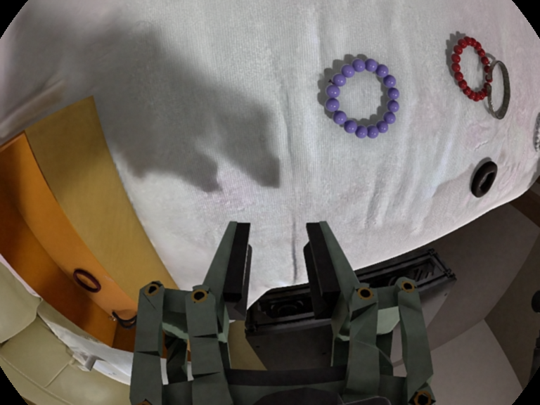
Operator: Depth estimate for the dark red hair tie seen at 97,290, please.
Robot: I'd estimate 8.7 in.
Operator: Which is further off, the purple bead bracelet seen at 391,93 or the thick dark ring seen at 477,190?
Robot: Looks like the thick dark ring.
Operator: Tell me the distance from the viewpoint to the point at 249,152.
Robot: 5.8 in, roughly.
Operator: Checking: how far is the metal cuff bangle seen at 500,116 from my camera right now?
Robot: It's roughly 4.8 in from the lens.
